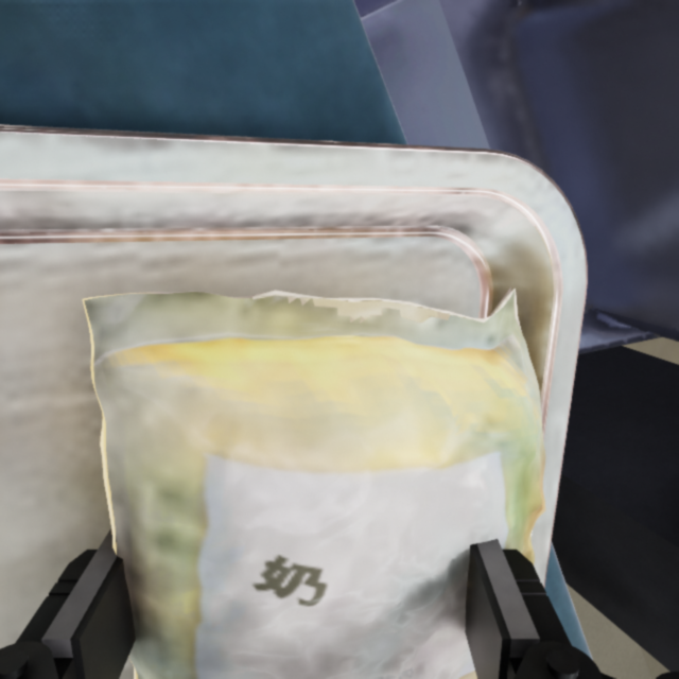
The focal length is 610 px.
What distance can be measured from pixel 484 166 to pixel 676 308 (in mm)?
222

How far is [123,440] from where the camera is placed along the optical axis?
116 millimetres

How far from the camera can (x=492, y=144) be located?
0.351 m

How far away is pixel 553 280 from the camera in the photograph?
0.543 ft

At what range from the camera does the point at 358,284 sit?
16.2cm

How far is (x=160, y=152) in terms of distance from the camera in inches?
4.60

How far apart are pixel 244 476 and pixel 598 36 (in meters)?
0.254

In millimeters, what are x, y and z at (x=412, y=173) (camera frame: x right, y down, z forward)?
(17, -38, 139)

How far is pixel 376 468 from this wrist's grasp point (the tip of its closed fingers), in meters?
0.040

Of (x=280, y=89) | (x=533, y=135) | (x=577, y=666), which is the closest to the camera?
(x=577, y=666)

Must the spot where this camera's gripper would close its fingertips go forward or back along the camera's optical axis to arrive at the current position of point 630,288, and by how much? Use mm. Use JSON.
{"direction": "forward", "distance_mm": 191}

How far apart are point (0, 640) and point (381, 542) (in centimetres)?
10.1

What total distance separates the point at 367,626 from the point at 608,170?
0.262 m

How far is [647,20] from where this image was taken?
241 mm

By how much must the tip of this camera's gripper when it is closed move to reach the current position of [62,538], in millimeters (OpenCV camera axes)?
(-59, -3, 2)

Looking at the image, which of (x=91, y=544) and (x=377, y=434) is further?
(x=91, y=544)

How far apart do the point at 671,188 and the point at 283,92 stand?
0.212 meters

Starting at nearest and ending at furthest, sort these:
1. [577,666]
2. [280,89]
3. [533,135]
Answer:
1. [577,666]
2. [280,89]
3. [533,135]

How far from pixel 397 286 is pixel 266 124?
5.4cm

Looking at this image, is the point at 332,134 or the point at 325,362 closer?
the point at 325,362

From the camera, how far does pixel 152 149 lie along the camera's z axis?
0.116 meters

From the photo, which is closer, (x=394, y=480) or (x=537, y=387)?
(x=394, y=480)

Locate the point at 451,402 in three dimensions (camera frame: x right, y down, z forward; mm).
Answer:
(24, 14, 132)

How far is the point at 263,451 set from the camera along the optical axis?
0.114 meters

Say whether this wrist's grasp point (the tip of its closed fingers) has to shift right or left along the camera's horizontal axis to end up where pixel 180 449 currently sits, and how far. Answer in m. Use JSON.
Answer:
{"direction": "left", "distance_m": 0.021}

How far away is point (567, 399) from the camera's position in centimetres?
17.7

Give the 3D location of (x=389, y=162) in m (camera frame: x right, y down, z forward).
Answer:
(0.011, -0.040, 0.136)
